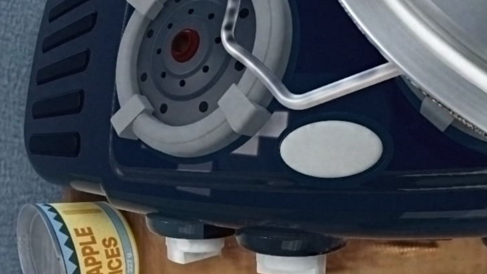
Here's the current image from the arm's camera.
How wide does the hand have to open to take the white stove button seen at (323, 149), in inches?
Roughly 0.6 in.
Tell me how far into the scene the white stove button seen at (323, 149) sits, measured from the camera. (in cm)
8.8 cm.
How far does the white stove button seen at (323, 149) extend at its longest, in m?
close to 0.029 m
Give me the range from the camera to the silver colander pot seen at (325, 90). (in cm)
The depth is 4.8 cm.
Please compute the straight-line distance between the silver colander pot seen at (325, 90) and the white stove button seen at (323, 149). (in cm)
Straight line: 4.3 cm.
